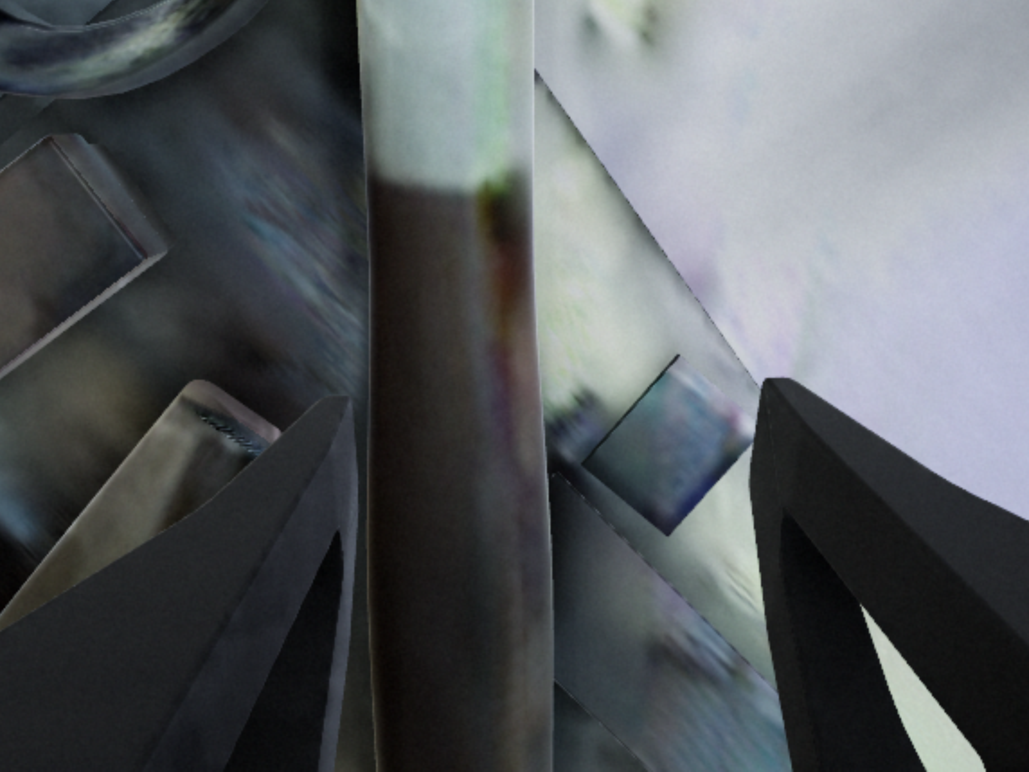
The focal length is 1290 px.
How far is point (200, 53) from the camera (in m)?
0.177
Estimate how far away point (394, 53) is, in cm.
17.2
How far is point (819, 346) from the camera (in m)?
0.212
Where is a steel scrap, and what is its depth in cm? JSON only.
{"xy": [675, 439], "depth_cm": 21.6}
